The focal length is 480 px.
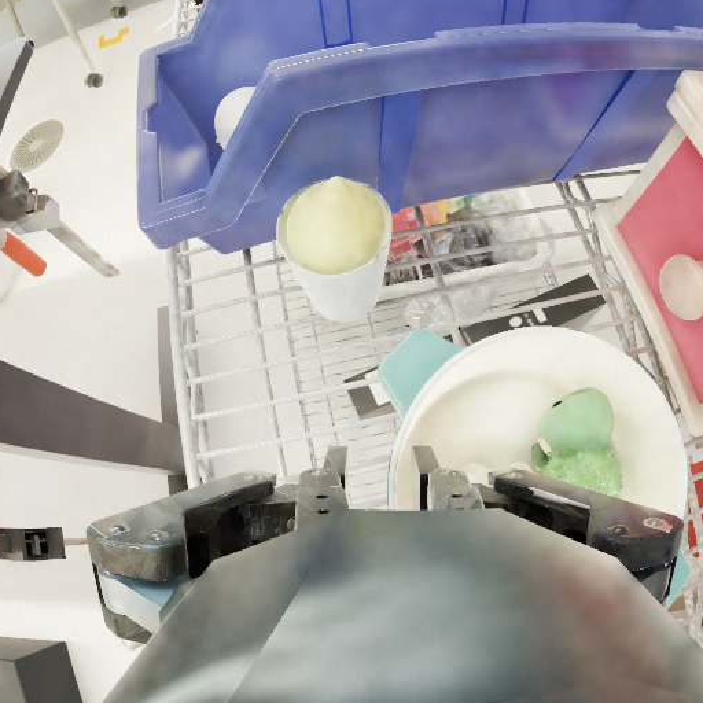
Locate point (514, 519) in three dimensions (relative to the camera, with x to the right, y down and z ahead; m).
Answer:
(0.017, 0.018, 0.048)

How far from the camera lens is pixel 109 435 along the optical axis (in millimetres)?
574

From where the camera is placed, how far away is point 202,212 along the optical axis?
0.19m

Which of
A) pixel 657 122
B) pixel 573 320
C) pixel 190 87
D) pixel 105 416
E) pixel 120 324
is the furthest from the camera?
pixel 120 324

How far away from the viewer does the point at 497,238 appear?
78.2cm

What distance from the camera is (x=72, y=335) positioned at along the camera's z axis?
103.4cm

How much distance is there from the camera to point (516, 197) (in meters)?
0.79

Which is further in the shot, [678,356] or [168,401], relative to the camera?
[168,401]

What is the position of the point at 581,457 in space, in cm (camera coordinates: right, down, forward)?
(10.3, 4.8, 19.4)

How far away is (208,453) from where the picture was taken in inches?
9.27

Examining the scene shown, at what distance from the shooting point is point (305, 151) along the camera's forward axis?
18.6 cm

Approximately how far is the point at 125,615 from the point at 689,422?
27.3 centimetres

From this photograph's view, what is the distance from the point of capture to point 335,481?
0.426 ft

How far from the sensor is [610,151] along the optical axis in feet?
0.80

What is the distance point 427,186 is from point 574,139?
8.6 cm

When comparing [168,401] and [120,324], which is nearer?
[168,401]

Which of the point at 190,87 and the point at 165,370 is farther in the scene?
the point at 165,370

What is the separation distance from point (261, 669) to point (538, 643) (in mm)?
18

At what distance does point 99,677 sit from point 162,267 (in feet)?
3.21

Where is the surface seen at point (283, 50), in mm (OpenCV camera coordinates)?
(-42, -179, 244)

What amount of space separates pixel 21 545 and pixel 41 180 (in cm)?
137.3

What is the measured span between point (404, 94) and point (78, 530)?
109.0cm

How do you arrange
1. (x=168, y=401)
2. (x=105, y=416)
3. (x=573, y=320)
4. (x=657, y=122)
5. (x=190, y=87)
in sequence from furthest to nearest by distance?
(x=168, y=401), (x=573, y=320), (x=105, y=416), (x=190, y=87), (x=657, y=122)
